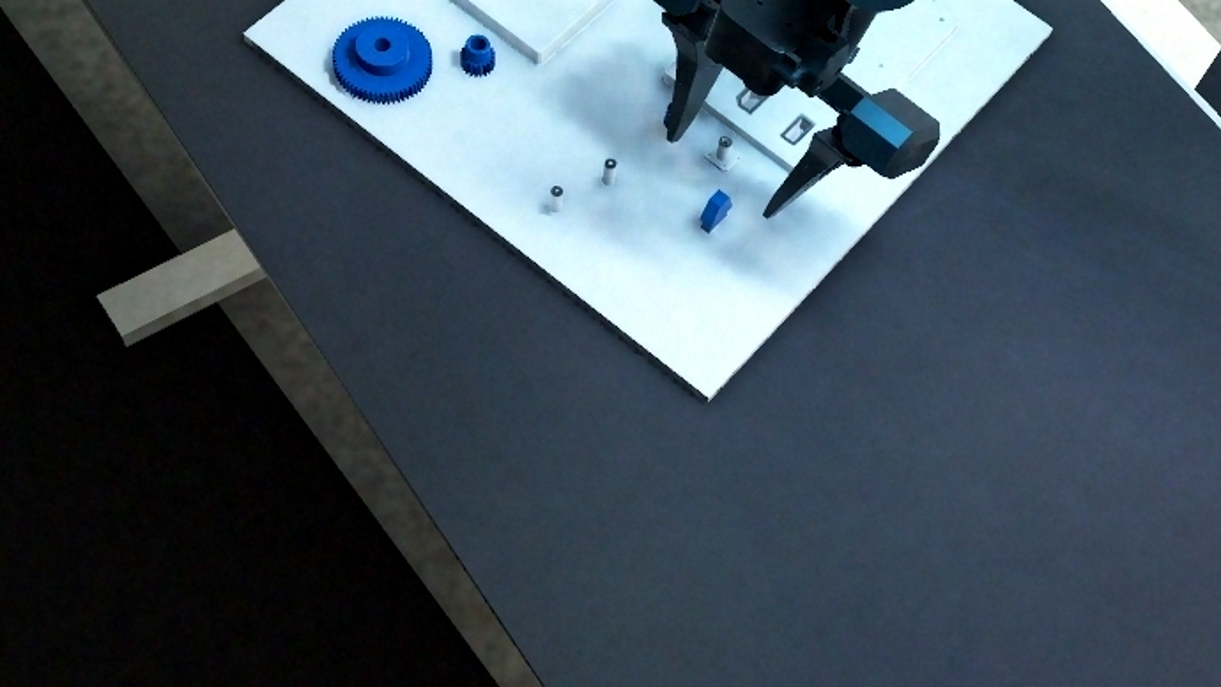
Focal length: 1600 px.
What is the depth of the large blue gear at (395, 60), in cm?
99.8
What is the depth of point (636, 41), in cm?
105.7
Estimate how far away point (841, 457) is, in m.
0.953
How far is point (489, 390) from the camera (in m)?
0.944
